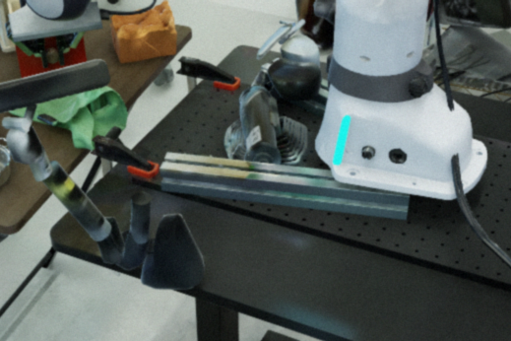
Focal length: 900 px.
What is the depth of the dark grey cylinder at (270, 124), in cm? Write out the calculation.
Real size ≈ 11.0 cm
Endpoints: (235, 121), (306, 129)
Apparent size = √((306 - 235)² + (129 - 121)²) = 71 px
Depth = focal length · real size / apparent size = 900 · 11.0 / 71 = 139.4 cm
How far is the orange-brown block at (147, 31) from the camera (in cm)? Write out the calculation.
Real size ≈ 11.6 cm
Endpoints: (112, 38), (175, 26)
Apparent size = √((175 - 112)² + (38 - 26)²) = 64 px
Depth = focal length · real size / apparent size = 900 · 11.6 / 64 = 163.1 cm
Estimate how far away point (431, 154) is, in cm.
111.7
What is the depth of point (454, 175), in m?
1.105
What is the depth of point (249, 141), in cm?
125.9
